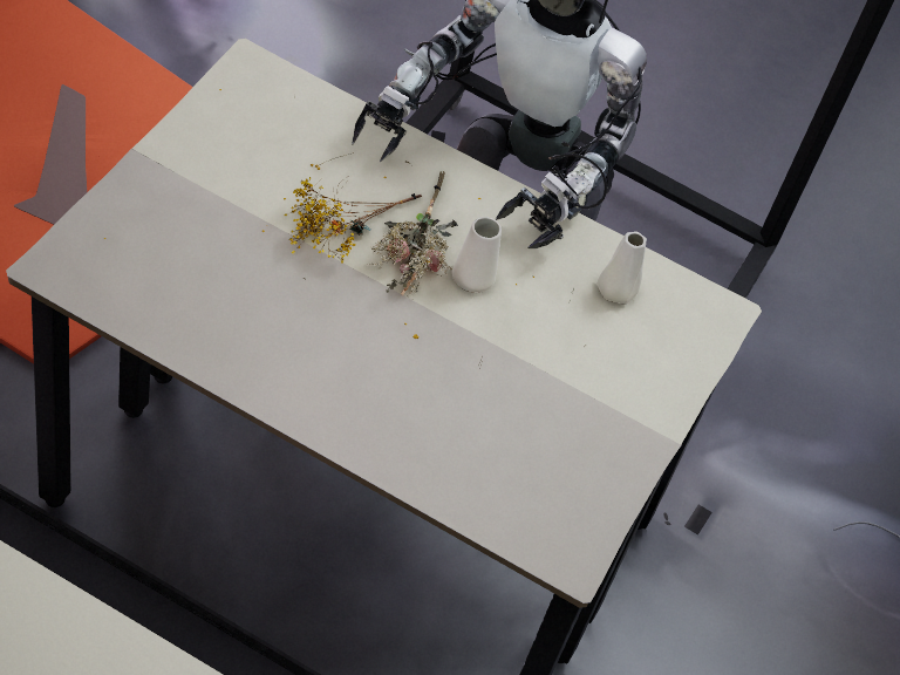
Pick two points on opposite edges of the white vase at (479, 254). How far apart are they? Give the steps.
True size ≈ 7.2 cm
Edges: (459, 251), (497, 257)
Size in pixels = √((497 - 459)² + (257 - 251)²) = 38 px
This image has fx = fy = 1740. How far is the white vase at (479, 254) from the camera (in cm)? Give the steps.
Depth = focal length · true size / size in pixels = 1740 · 7.2 / 38 = 329.7 cm
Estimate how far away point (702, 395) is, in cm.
317.2
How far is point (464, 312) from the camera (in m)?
3.20
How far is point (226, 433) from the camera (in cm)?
388.6
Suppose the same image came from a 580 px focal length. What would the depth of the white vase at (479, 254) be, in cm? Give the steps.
Depth = focal length · true size / size in pixels = 580 · 7.2 / 38 = 109.9 cm
